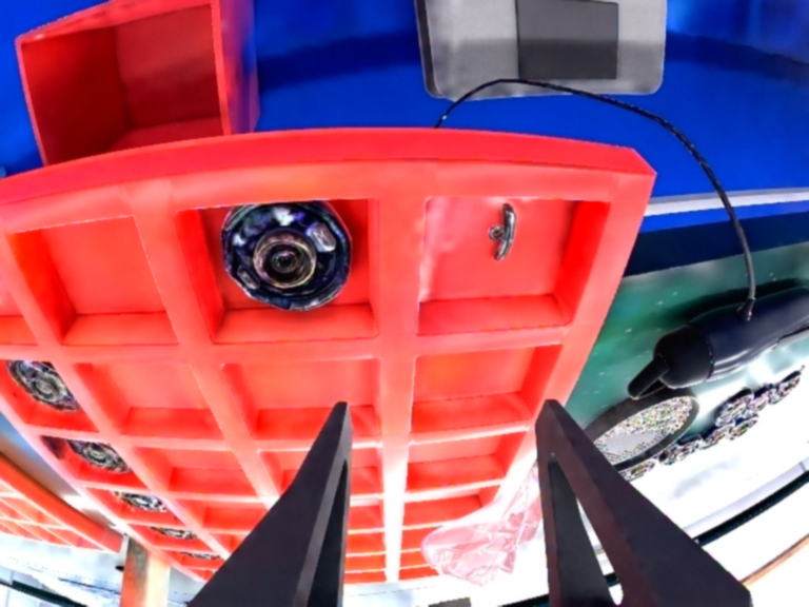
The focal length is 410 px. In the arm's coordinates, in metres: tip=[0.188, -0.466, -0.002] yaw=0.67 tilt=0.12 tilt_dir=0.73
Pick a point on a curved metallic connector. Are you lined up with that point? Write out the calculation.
Curved metallic connector: at (509, 209)
Going straight down, the gripper lands at: (419, 292)
Offset right in the picture ≈ 0.035 m
Offset up in the picture ≈ 0.027 m
Picture right, in the arm's axes = (cos(yaw), sin(yaw)) = (cos(0.67), sin(0.67)) = (0.784, 0.621)
Picture up, in the arm's axes = (-sin(yaw), cos(yaw)) = (-0.621, 0.784)
Move = offset right · picture right + offset up · picture up = 0.035 · (0.784, 0.621) + 0.027 · (-0.621, 0.784) = (0.011, 0.043) m
Goal = tip + move = (0.188, -0.466) + (0.011, 0.043) = (0.199, -0.423) m
Length of the move = √(0.011² + 0.043²) = 0.044 m
Lined up (within 0.02 m)? 0.044 ≥ 0.02, so no
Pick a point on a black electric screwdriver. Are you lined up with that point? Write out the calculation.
Black electric screwdriver: at (727, 332)
Going straight down, the gripper lands at: (419, 292)
Offset right in the picture ≈ 0.177 m
Offset up in the picture ≈ -0.037 m
Picture right, in the arm's axes = (cos(yaw), sin(yaw)) = (cos(0.67), sin(0.67)) = (0.784, 0.621)
Picture up, in the arm's axes = (-sin(yaw), cos(yaw)) = (-0.621, 0.784)
Move = offset right · picture right + offset up · picture up = 0.177 · (0.784, 0.621) + (-0.037) · (-0.621, 0.784) = (0.162, 0.081) m
Goal = tip + move = (0.188, -0.466) + (0.162, 0.081) = (0.350, -0.385) m
Length of the move = √(0.162² + 0.081²) = 0.181 m
Lined up (within 0.02 m)? 0.181 ≥ 0.02, so no
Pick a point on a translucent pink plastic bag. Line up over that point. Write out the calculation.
Translucent pink plastic bag: at (477, 555)
Going straight down, the gripper lands at: (419, 292)
Offset right in the picture ≈ 0.047 m
Offset up in the picture ≈ -0.242 m
Picture right, in the arm's axes = (cos(yaw), sin(yaw)) = (cos(0.67), sin(0.67)) = (0.784, 0.621)
Picture up, in the arm's axes = (-sin(yaw), cos(yaw)) = (-0.621, 0.784)
Move = offset right · picture right + offset up · picture up = 0.047 · (0.784, 0.621) + (-0.242) · (-0.621, 0.784) = (0.187, -0.161) m
Goal = tip + move = (0.188, -0.466) + (0.187, -0.161) = (0.375, -0.627) m
Length of the move = √(0.187² + (-0.161)²) = 0.247 m
Already lined up (within 0.02 m)? 0.247 ≥ 0.02, so no
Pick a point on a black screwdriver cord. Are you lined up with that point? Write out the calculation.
Black screwdriver cord: at (730, 213)
Going straight down, the gripper lands at: (419, 292)
Offset right in the picture ≈ 0.173 m
Offset up in the picture ≈ 0.021 m
Picture right, in the arm's axes = (cos(yaw), sin(yaw)) = (cos(0.67), sin(0.67)) = (0.784, 0.621)
Picture up, in the arm's axes = (-sin(yaw), cos(yaw)) = (-0.621, 0.784)
Move = offset right · picture right + offset up · picture up = 0.173 · (0.784, 0.621) + 0.021 · (-0.621, 0.784) = (0.123, 0.124) m
Goal = tip + move = (0.188, -0.466) + (0.123, 0.124) = (0.311, -0.342) m
Length of the move = √(0.123² + 0.124²) = 0.175 m
Lined up (within 0.02 m)? 0.175 ≥ 0.02, so no
